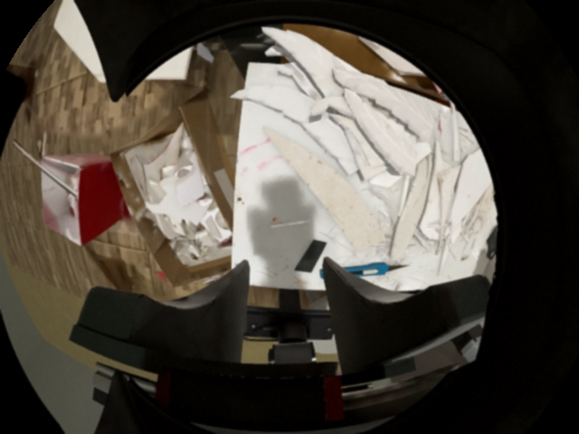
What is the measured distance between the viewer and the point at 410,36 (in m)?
0.011

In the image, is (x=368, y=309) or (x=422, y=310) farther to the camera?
(x=368, y=309)

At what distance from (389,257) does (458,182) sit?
227mm

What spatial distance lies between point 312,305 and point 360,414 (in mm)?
672

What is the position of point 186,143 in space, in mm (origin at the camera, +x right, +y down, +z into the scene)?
(-333, -239, 635)

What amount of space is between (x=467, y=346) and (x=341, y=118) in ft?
1.941

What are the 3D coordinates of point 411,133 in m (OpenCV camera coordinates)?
(0.221, -0.152, 0.338)

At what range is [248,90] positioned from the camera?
0.315m

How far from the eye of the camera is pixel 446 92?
11mm

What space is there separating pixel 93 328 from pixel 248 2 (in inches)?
2.35

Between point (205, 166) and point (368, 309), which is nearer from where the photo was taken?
point (368, 309)

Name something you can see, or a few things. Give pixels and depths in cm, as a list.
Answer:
- white foam scrap (353,81): 28.3 cm
- large white offcut (469,195): 37.8 cm
- long beige foam offcut (339,206): 38.5 cm
- white scraps (149,154): 63.6 cm
- red bin (72,192): 53.7 cm
- cardboard box (211,161): 68.9 cm

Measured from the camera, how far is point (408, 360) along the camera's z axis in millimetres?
66

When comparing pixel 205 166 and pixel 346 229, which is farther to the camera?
pixel 205 166

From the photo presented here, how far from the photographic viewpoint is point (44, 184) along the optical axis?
495 millimetres

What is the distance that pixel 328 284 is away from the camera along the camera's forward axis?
0.132 m

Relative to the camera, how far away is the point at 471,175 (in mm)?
365

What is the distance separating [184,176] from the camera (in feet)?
2.111
